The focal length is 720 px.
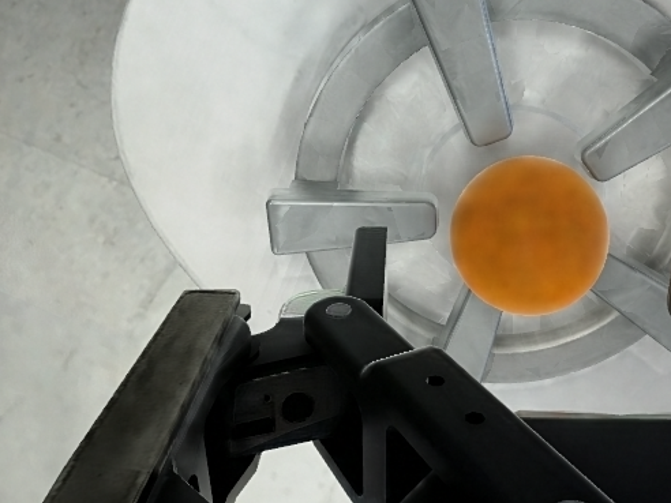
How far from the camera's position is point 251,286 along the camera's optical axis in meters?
0.244

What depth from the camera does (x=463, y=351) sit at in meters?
0.219

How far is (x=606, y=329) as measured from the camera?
22.6 centimetres

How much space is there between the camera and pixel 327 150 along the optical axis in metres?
0.210

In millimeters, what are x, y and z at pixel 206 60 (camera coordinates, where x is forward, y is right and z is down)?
(214, -37, -56)

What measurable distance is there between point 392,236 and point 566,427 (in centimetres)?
11.5

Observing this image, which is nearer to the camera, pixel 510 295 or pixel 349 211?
pixel 510 295

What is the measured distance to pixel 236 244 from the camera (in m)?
0.238

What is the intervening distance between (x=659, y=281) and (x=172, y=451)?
0.163 m

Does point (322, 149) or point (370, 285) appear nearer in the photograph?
point (370, 285)

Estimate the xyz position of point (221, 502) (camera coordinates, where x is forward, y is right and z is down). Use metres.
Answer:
(0.113, -0.017, 0.039)

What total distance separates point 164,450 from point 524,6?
15.2cm

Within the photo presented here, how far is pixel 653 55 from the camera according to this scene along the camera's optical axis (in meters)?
0.190

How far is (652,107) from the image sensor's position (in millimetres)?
182

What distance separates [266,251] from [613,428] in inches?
6.23

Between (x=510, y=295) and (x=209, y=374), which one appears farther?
(x=510, y=295)

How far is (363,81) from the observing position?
0.201m
